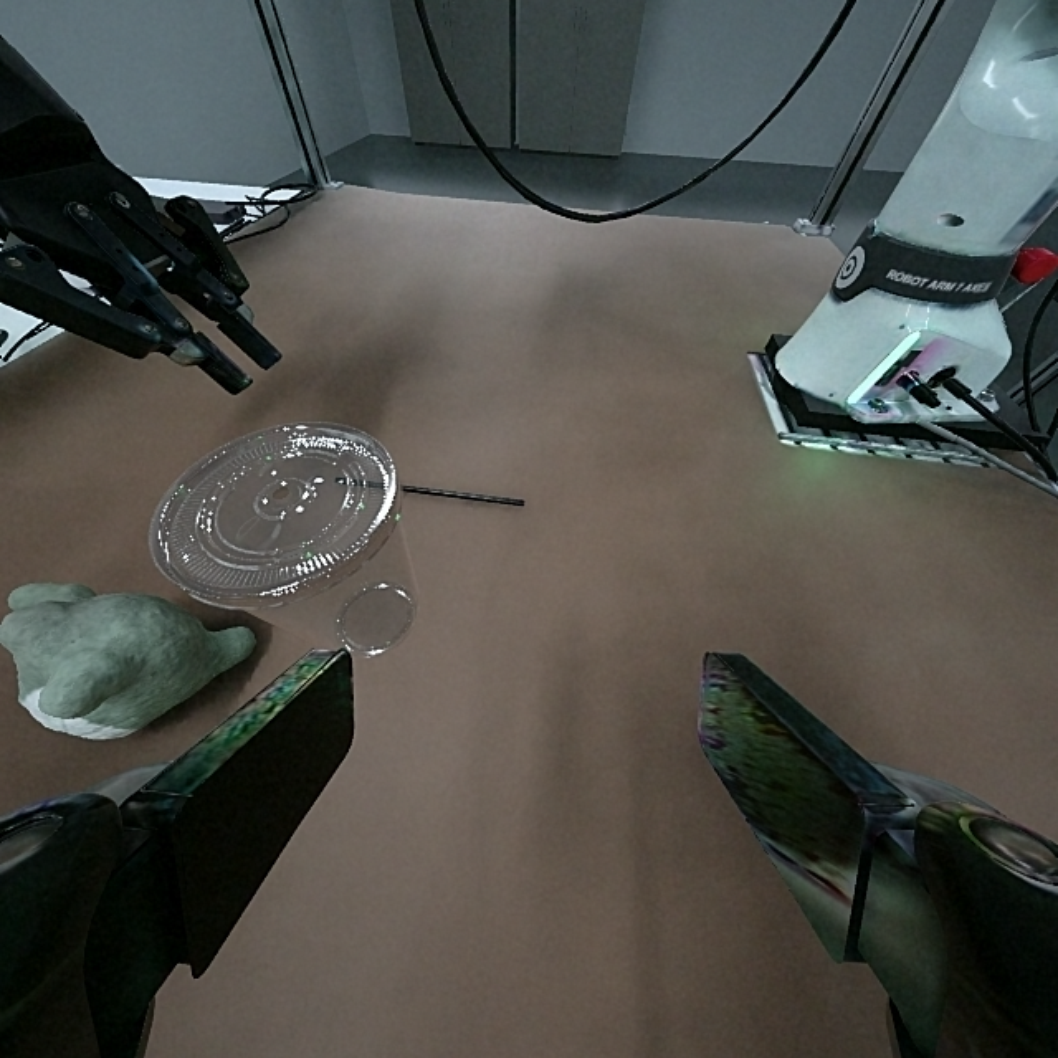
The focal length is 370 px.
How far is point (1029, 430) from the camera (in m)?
0.40
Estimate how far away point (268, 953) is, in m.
0.18
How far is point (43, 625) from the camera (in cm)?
18.5
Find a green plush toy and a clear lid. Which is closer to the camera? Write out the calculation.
Green plush toy: pixel (83, 657), depth ≈ 18.5 cm
Clear lid: pixel (227, 552), depth ≈ 14.8 cm
Depths: 14.8 < 18.5
Answer: clear lid
